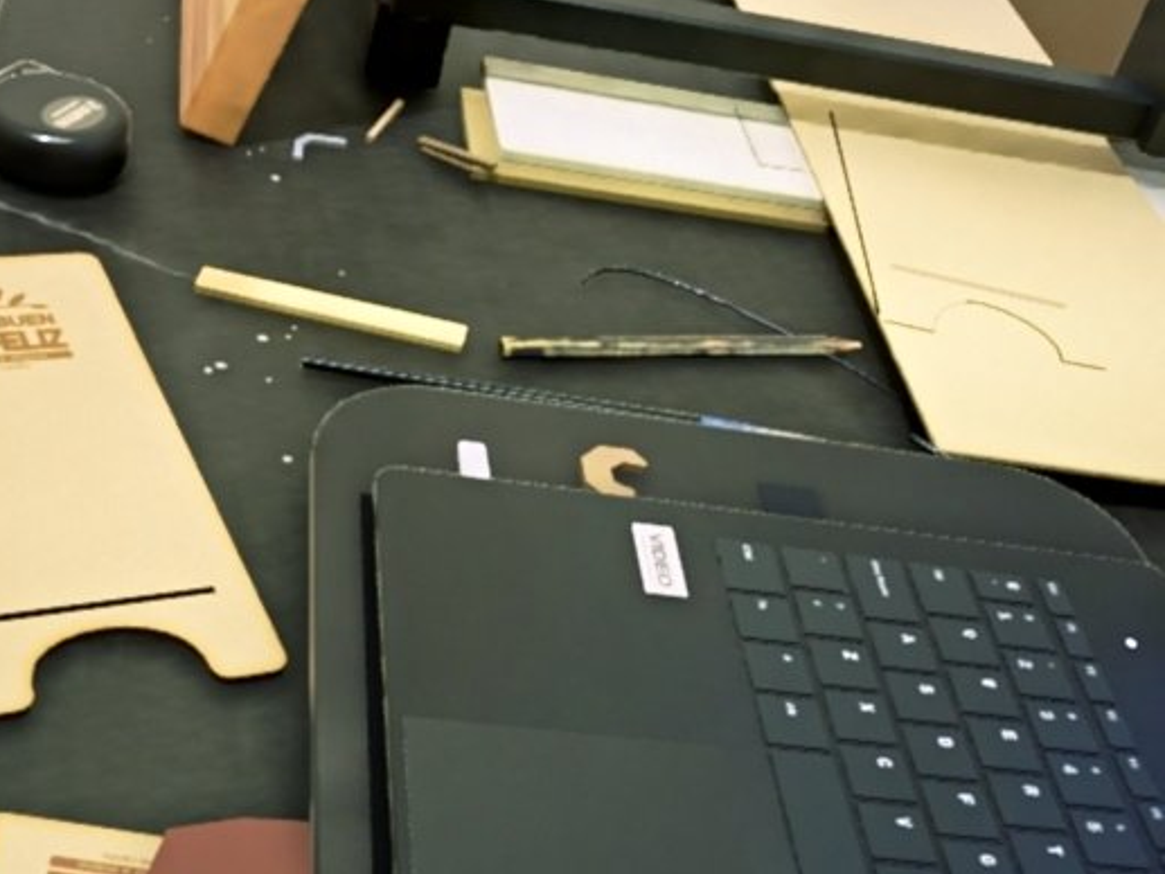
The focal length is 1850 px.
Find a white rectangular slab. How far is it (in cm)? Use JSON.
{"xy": [681, 156], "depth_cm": 70.9}
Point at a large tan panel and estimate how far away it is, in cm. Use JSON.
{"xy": [70, 406], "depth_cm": 52.6}
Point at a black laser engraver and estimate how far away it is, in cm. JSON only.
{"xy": [1003, 82], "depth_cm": 73.5}
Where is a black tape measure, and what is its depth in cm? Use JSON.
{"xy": [46, 136], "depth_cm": 60.2}
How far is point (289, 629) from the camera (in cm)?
47.9
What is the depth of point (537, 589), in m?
0.471
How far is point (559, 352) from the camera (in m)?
0.600
